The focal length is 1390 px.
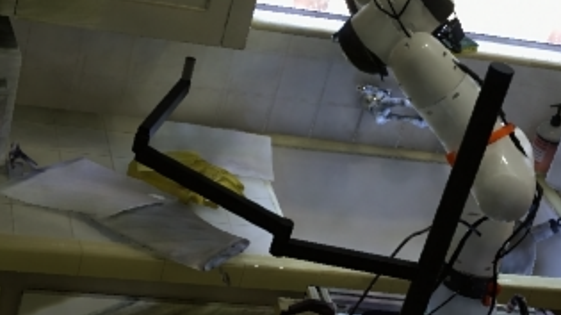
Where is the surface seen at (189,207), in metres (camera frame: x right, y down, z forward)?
(-0.185, 0.102, 2.837)

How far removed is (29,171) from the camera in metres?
2.80

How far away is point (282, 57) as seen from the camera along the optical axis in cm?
310.9

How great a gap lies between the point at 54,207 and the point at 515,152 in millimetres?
905

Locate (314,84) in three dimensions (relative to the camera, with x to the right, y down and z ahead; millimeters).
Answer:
(77, -166, 3163)

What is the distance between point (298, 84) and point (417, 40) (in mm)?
832

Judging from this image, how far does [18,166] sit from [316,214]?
775mm

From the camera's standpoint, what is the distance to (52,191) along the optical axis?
8.995 ft

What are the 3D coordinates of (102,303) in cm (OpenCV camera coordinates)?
(-33.9, 27.8, 265.2)

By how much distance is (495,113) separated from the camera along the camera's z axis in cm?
184.5

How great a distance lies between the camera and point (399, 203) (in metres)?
3.32

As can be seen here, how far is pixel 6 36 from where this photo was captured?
8.824ft

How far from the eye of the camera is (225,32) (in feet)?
8.83

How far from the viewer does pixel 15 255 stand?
8.370 feet

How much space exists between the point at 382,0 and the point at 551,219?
1.00m

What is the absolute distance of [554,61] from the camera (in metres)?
3.29
